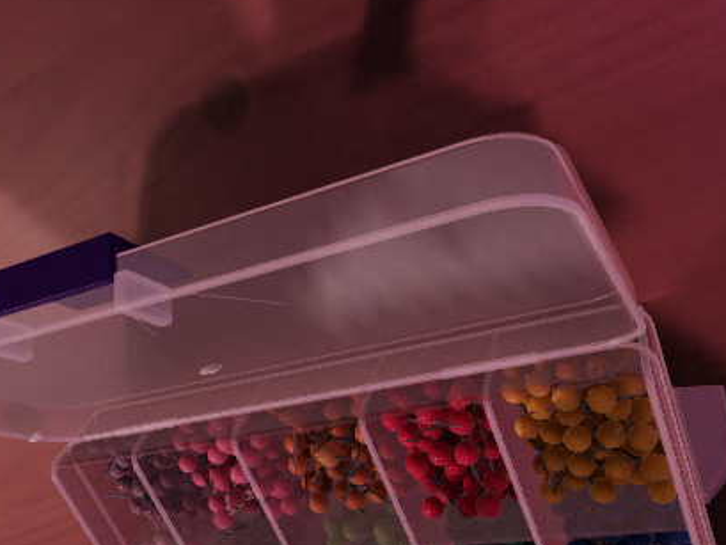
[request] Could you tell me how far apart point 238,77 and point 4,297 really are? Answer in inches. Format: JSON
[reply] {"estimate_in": 2.4}
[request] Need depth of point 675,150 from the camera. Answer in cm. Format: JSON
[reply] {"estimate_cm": 12.9}
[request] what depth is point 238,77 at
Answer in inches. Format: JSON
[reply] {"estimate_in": 5.4}
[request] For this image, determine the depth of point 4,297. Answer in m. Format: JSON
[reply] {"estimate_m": 0.098}
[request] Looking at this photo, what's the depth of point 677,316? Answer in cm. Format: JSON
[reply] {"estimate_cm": 14.1}
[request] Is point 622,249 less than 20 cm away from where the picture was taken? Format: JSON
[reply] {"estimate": true}
